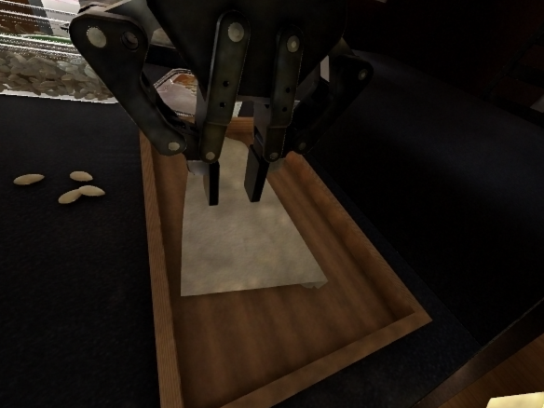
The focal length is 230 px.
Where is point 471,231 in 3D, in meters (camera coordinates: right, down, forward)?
(0.229, 0.032, 0.271)

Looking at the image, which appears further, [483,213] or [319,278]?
[483,213]

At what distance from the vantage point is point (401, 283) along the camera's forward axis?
0.540 ft

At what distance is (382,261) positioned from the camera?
0.575 feet

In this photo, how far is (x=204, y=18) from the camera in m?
0.09

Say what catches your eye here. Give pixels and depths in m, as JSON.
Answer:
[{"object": "wooden tray", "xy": [165, 353], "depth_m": 0.104}]

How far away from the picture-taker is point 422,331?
0.17 meters

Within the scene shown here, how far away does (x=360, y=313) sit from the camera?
0.16 metres

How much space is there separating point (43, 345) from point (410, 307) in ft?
0.71

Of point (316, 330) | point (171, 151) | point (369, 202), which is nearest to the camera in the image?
point (171, 151)

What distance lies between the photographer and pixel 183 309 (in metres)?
0.14

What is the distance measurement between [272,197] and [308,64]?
0.402 ft

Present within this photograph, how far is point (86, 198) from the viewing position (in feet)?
0.60

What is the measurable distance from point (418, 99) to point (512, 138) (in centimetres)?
23.3

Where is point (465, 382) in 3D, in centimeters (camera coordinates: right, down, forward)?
(36.9, 34.3, 44.4)

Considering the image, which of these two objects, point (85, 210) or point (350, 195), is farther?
point (350, 195)

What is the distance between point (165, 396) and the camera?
0.309ft

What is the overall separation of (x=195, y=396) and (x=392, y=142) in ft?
1.41
